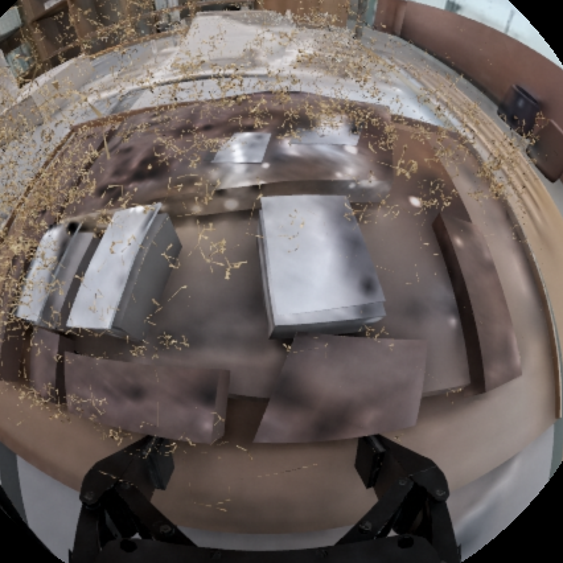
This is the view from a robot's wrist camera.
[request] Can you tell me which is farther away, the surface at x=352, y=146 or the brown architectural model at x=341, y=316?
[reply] the surface at x=352, y=146
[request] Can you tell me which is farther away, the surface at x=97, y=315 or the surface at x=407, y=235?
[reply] the surface at x=407, y=235
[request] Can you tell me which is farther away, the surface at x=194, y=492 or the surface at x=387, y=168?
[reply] the surface at x=387, y=168
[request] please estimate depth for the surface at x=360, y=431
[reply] 10.0 centimeters
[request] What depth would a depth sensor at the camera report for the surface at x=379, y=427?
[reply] 10.2 centimeters
